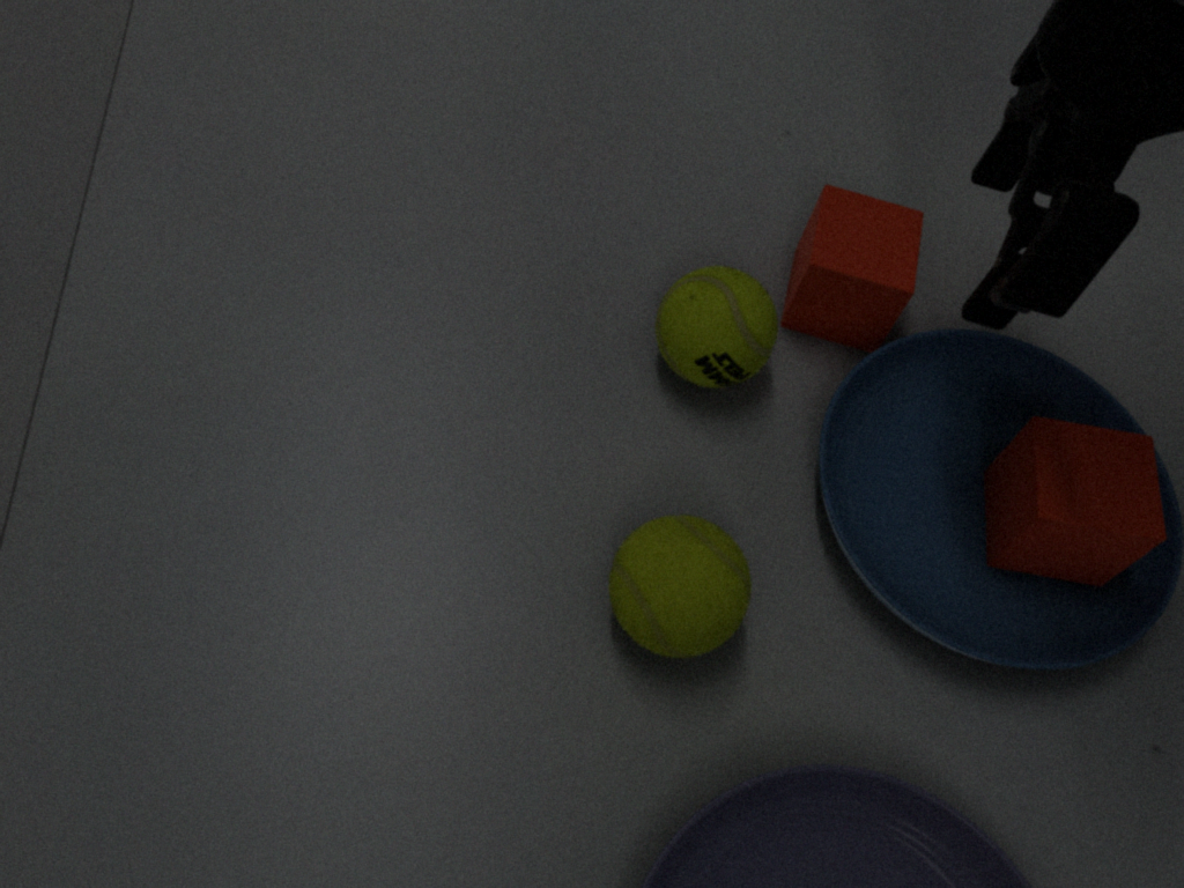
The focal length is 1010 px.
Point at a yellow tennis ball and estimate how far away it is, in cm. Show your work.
Position in the image: (668, 596)
Edge pixels: (674, 657), (685, 514)
Size in the image = √((685 - 674)² + (657 - 514)²) = 143 px
Real size ≈ 6.7 cm
Depth = focal length × real size / size in the image = 1010 × 6.7 / 143 = 47.3 cm
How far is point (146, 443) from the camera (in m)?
0.521
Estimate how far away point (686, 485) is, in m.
0.549
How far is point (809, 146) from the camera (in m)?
0.682
